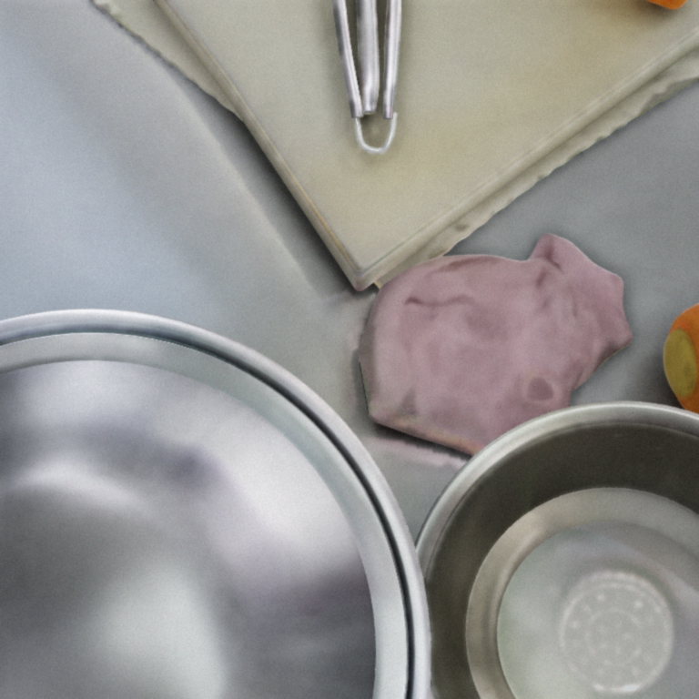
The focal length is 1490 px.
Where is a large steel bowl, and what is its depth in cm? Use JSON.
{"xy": [317, 404], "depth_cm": 77.5}
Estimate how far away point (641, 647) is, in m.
0.829
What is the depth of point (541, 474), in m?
0.831
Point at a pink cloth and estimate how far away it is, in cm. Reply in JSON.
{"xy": [449, 358], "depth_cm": 87.3}
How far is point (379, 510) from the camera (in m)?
0.759
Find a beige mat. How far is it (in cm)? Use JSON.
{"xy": [610, 122], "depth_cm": 94.1}
